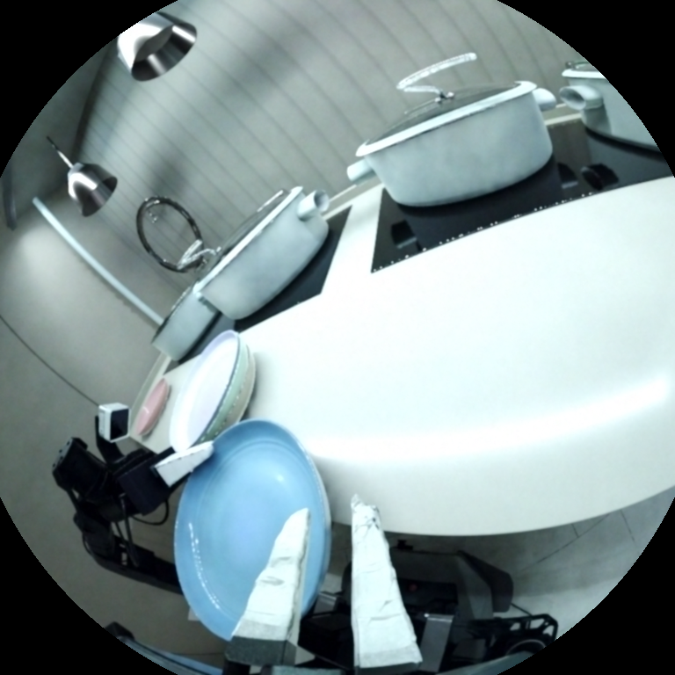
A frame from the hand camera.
Is the white pot at column 279, row 243 located at the right of the gripper, in this picture?
=> no
Can you tell me the distance from the gripper's fingers to the wide white pot at column 439, row 167?
=> 14.0 in
Horizontal and vertical move so the jaws point at the spot at column 464, row 387?
=> right by 3.5 in, then up by 1.1 in
What forward distance along the gripper's axis separates the fingertips from the green dish at column 219, row 420?
=> 6.0 in
Is the purple dish at column 195, row 409 positioned less than 10 in from the arm's fingertips?
=> no
